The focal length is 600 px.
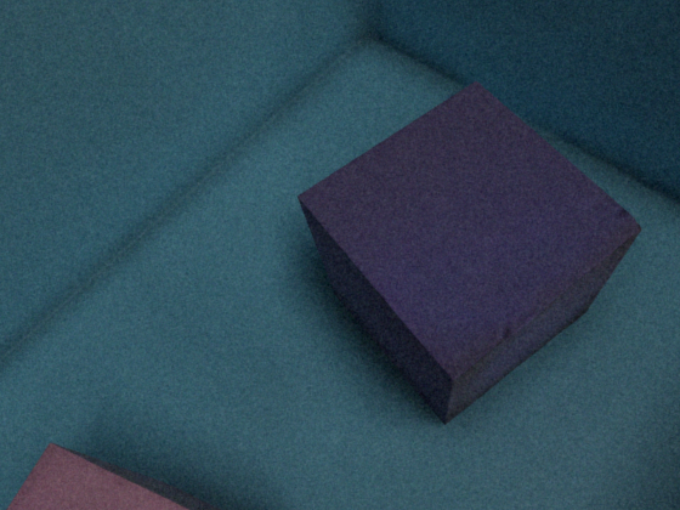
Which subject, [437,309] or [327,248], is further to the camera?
[327,248]

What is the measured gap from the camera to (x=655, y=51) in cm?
17.2

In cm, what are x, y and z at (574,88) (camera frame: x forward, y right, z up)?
(20.3, 8.2, 5.8)

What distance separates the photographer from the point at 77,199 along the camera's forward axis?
0.20 m

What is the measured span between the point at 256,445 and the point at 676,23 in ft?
0.57

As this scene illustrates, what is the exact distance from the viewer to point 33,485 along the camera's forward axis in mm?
128

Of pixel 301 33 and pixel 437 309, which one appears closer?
pixel 437 309

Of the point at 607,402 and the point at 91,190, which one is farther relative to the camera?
the point at 91,190

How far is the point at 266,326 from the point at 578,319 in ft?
0.34

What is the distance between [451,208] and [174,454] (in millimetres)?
116

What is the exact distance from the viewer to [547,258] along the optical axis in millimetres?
136

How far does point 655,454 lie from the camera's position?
16.6 centimetres

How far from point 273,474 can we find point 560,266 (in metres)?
0.11

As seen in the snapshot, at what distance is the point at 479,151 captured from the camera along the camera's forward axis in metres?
0.15

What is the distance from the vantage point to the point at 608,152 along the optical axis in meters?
0.21

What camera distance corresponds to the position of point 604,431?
0.561 feet

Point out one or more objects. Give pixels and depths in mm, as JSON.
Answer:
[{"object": "purple block", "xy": [458, 196], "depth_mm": 147}]

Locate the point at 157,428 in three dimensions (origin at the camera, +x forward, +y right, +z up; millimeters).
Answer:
(193, -58, -55)
